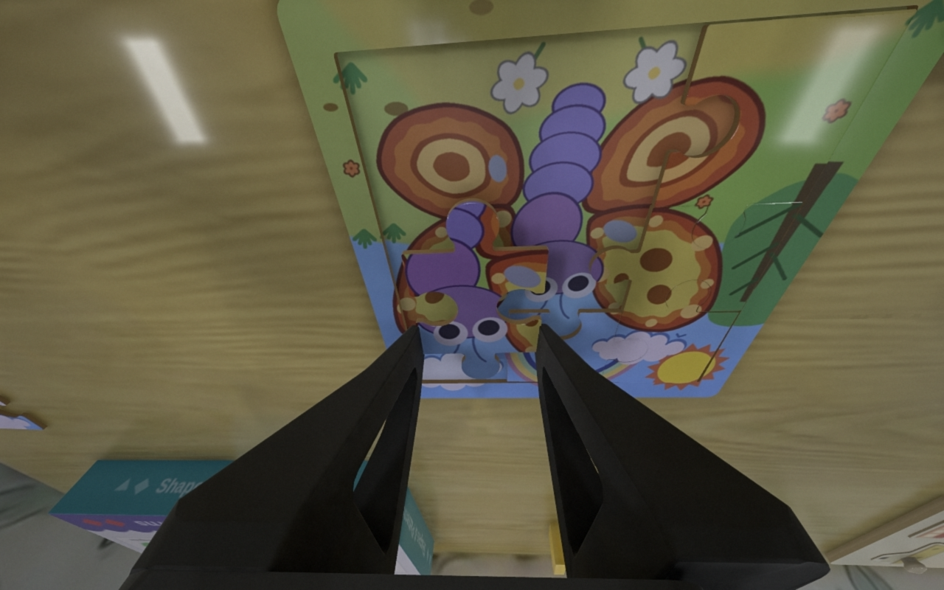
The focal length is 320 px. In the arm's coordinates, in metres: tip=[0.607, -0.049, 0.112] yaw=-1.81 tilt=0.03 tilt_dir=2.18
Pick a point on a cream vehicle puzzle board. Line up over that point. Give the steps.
Cream vehicle puzzle board: pixel (892, 538)
Spot straight below the gripper: (480, 311)
Offset right in the picture: about 0.314 m
Offset up in the picture: about -0.222 m
Picture right, in the arm's axes = (cos(yaw), sin(yaw)) = (cos(-1.81), sin(-1.81)) = (-0.237, -0.972)
Picture up, in the arm's axes = (-sin(yaw), cos(yaw)) = (0.972, -0.237)
Move = offset right * picture right + offset up * picture up = 0.314 * (-0.237, -0.972) + (-0.222) * (0.972, -0.237) = (-0.290, -0.253) m
Goal = tip + move = (0.607, -0.049) + (-0.290, -0.253) = (0.317, -0.302) m
Distance to move = sqrt((-0.290)^2 + (-0.253)^2) = 0.385 m
Already lined up (within 0.02 m)? 0.385 >= 0.02, so no
